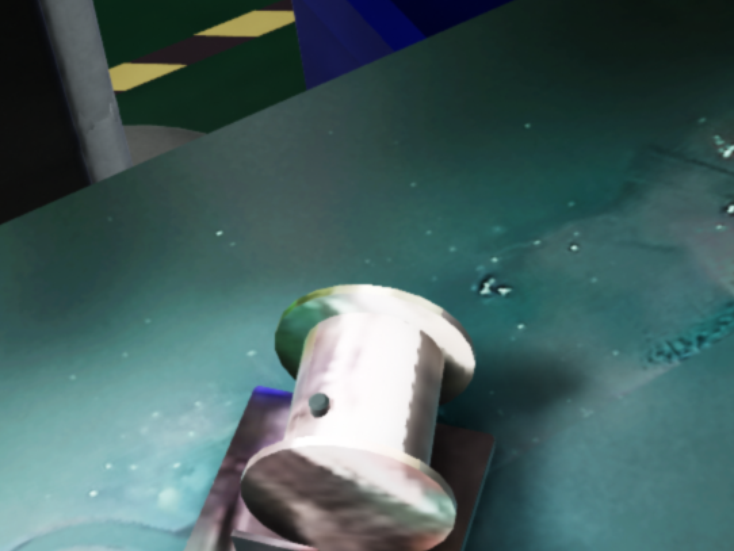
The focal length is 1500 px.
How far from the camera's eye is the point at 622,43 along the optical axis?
58.0 cm

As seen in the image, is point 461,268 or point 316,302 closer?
point 316,302

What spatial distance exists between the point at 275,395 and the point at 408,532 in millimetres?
80

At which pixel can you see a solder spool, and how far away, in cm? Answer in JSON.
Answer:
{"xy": [356, 421], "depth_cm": 40.5}

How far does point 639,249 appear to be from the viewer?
513 millimetres

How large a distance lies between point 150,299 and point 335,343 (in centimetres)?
11.6

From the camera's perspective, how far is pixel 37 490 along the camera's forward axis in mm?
473

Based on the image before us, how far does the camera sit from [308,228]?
533 millimetres

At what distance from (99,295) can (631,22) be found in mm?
232

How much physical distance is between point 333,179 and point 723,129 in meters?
0.14

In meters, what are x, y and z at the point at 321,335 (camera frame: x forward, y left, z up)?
(0.430, 0.013, -0.017)

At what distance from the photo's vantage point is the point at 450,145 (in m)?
0.55

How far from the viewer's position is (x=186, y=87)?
1650mm

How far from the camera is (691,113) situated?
0.55m

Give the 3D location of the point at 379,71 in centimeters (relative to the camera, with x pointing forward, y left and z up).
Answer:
(58.2, -0.5, 7.9)

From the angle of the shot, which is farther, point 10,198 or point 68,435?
point 10,198

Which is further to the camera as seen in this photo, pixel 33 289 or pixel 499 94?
pixel 499 94

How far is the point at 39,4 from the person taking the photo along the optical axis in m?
0.69
